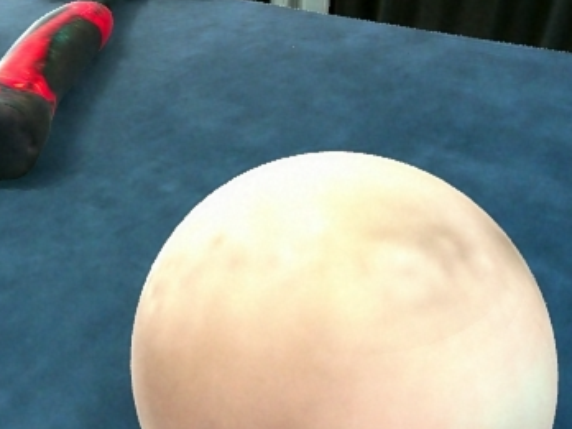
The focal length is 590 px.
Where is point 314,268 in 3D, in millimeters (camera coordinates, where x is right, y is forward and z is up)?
(3, 68, -6)

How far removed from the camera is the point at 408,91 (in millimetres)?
268

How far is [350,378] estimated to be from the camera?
6.4 cm

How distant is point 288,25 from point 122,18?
0.331 ft

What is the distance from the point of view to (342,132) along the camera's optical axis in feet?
0.754

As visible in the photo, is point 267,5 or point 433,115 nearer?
point 433,115

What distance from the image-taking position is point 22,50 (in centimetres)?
22.3

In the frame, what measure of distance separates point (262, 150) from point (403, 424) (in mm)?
159

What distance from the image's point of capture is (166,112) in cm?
23.9

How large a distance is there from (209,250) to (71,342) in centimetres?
7.3

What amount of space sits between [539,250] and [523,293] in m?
0.104

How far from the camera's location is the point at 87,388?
0.397 feet

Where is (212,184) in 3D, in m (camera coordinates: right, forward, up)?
(-0.024, 0.192, 0.010)

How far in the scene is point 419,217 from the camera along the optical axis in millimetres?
74

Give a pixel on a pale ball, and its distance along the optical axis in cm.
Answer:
[265, 319], 6.7 cm

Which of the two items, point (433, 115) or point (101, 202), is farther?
point (433, 115)

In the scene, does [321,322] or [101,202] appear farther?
[101,202]

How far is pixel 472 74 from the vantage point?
288mm
